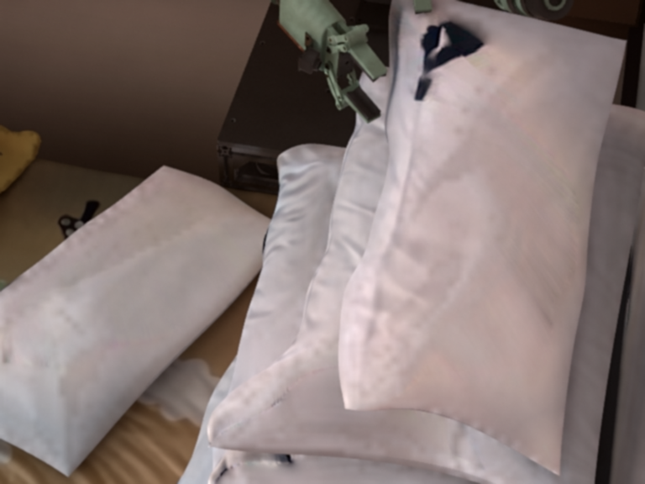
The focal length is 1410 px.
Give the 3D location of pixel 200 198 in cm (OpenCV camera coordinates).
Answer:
(-21.7, -7.7, 250.8)

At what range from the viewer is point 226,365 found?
2.36 m

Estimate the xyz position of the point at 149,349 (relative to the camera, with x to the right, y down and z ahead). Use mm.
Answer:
(-279, 174, 2283)

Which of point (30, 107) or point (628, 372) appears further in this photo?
point (30, 107)

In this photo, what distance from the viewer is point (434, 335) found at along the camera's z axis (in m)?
1.55

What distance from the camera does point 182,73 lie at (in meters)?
3.27

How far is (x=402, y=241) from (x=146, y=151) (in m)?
1.54

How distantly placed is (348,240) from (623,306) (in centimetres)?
79.3

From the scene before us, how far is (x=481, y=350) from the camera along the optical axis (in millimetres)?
1576

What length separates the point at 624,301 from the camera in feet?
7.97

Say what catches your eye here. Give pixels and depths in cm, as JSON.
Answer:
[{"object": "white pillow", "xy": [474, 86], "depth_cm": 178.4}]

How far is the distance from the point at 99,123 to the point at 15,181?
55.3 centimetres

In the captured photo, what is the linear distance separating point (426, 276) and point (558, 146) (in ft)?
0.91

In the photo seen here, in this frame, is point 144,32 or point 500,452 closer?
point 500,452

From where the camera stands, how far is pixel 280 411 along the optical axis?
1646 millimetres

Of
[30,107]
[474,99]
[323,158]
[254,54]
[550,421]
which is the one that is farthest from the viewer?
[30,107]

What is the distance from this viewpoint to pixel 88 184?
2.63 meters

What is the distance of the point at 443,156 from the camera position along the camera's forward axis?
5.587 ft
